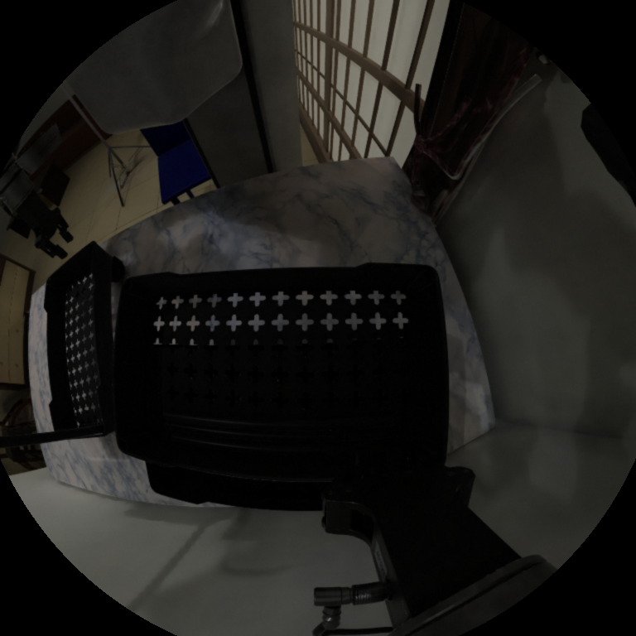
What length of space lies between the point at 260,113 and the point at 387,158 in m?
0.296

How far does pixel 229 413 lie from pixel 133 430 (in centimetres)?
12.8

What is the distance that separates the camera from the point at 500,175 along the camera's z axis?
24.2 centimetres

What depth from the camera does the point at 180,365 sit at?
24.2cm

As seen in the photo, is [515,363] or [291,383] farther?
[515,363]

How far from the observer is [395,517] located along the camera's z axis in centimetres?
7.4

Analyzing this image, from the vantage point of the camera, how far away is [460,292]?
1.261ft

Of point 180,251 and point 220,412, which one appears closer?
point 220,412

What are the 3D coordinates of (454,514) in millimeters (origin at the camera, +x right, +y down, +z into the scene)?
(58, 84, 66)

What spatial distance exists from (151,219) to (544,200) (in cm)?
71.6

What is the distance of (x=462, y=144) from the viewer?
0.239m

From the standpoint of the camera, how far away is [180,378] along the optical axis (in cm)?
23.9

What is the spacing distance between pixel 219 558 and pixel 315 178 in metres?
0.658

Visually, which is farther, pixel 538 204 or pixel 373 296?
pixel 373 296

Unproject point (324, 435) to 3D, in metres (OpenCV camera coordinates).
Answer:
(0.006, 0.118, 0.222)

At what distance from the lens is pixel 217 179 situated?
0.556 metres

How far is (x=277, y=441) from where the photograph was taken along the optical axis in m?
0.227
